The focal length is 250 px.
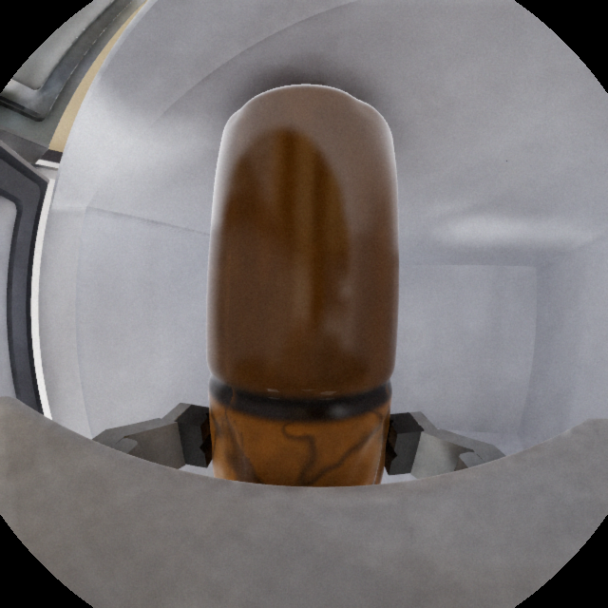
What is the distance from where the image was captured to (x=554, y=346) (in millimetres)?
229

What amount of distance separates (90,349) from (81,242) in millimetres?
87

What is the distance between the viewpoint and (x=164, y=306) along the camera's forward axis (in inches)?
8.68

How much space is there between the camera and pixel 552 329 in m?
0.24

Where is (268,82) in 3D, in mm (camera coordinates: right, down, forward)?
(-12, -74, 62)

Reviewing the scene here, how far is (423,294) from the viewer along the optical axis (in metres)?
0.42

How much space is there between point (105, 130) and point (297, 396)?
129 mm

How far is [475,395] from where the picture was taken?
0.36m

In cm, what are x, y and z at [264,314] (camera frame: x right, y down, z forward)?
(-0.8, 0.2, 5.2)

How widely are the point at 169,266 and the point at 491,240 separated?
33.8 cm

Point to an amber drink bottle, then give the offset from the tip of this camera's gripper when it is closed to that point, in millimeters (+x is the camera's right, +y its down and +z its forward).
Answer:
(302, 207), offset (1, -67, -37)

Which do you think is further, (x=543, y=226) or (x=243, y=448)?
(x=543, y=226)

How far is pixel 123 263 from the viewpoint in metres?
0.18

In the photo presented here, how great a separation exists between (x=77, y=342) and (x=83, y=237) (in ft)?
0.28

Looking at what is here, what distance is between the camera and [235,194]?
0.183 feet

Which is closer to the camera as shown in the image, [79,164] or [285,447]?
[285,447]

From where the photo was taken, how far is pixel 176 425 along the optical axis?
68mm
